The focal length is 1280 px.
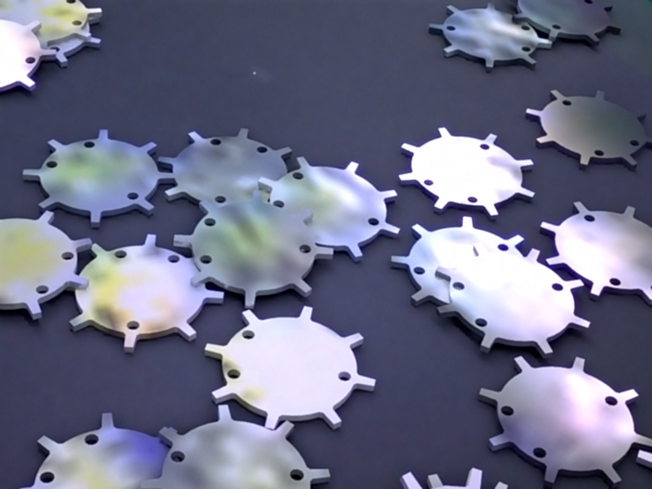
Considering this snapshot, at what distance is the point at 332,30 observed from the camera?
45.8cm

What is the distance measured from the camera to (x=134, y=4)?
45.9 cm

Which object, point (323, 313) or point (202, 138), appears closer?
point (323, 313)

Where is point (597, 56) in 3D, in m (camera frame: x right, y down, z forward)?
(0.098, -0.068, 0.461)

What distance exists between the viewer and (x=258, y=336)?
1.096 feet

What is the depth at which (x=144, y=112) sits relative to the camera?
0.410 m

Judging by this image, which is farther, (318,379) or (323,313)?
(323,313)

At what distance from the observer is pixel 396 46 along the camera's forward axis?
454mm

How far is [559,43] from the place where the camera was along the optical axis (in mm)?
465

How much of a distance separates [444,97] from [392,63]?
0.084 ft

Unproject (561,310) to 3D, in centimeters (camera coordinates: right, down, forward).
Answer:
(6.4, 1.8, 34.9)

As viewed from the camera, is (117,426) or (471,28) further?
(471,28)

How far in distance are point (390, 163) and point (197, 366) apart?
10.7cm

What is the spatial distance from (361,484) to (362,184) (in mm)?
111

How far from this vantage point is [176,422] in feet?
1.026

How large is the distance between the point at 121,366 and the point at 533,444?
0.105 m

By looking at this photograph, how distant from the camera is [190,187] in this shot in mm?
378
